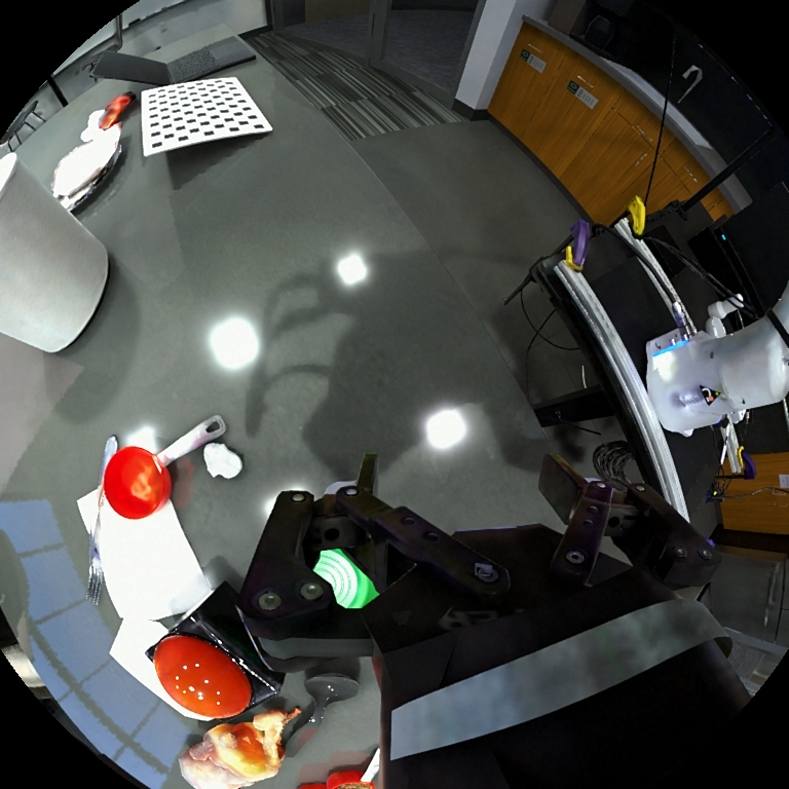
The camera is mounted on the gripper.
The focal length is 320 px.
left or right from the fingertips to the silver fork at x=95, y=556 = left
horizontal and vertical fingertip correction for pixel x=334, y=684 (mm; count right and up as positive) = -99, -284
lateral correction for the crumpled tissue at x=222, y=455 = left
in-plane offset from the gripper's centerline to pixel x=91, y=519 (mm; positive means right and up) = -376, -117
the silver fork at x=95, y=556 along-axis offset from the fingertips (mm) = 15
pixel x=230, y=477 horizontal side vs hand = left
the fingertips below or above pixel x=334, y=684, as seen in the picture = above
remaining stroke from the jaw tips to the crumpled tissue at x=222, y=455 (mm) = 86
